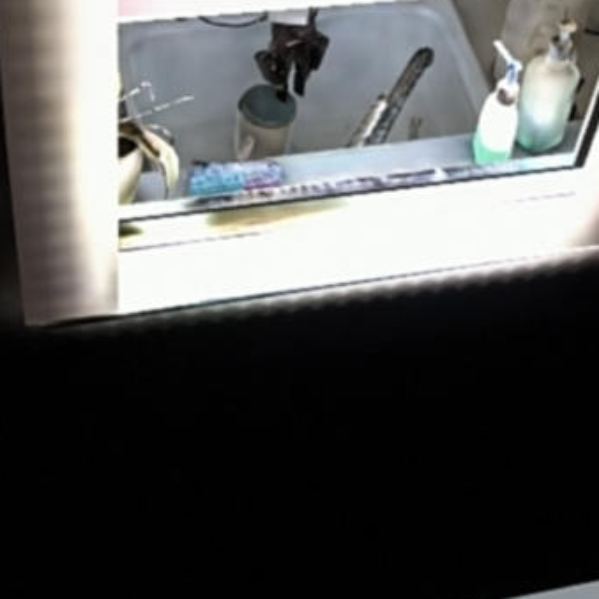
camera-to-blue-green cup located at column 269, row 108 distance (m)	2.4
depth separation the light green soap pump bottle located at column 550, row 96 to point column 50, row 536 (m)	0.3
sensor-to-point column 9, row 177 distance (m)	1.5
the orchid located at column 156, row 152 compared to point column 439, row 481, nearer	orchid located at column 156, row 152
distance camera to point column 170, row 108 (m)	2.5
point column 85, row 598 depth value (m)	2.3
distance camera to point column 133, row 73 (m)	2.4
